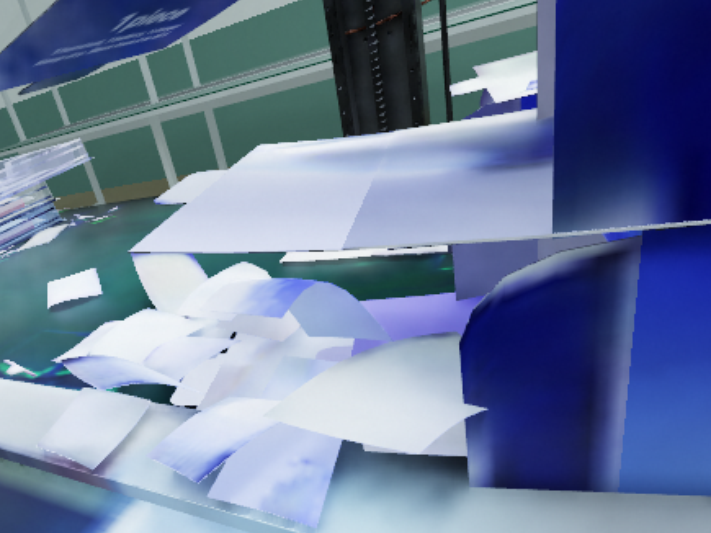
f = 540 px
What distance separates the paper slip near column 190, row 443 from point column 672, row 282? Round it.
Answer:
5 in.
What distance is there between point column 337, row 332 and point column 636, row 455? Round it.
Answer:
4 in.
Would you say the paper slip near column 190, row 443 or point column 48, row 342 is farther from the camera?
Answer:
Point column 48, row 342.
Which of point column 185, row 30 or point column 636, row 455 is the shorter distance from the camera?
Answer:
Point column 636, row 455.
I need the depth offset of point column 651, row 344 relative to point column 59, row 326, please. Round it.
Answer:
-7 in.
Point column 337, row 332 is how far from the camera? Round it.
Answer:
9 in.
